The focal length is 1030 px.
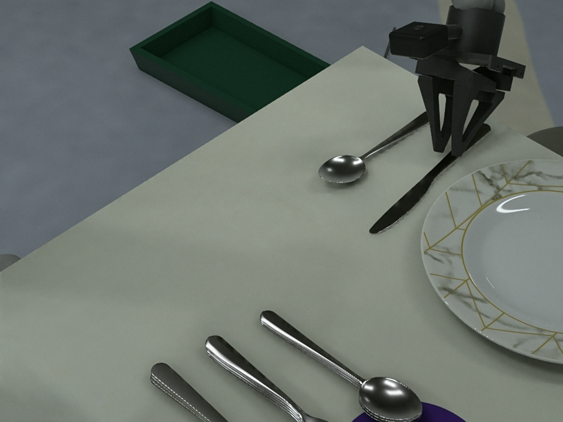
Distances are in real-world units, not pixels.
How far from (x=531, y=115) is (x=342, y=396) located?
1.543 metres

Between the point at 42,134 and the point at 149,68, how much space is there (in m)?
0.296

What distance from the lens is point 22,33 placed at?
2503mm

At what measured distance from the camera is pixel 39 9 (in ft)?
8.453

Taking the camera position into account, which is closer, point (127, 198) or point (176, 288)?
point (176, 288)

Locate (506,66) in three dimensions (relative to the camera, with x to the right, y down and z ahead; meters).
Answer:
(0.220, -0.142, 1.003)

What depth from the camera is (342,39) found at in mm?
2472

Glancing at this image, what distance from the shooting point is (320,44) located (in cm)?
245.8

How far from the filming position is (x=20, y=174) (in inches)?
84.27

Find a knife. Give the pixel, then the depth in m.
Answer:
[380, 225], 0.987 m

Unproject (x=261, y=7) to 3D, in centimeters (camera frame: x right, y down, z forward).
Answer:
(-5.0, -51.1, 257.3)

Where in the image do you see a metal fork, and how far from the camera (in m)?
[224,348], 0.870 m

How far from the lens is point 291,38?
2.478 metres

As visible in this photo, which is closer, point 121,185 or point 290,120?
point 290,120

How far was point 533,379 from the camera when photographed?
2.821 feet

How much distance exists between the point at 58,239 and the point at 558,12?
6.163 feet

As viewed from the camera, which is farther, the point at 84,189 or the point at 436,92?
the point at 84,189

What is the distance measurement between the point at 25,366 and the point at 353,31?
1.765m

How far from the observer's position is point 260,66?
2380 mm

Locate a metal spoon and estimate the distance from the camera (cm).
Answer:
(404,405), 82.6 cm
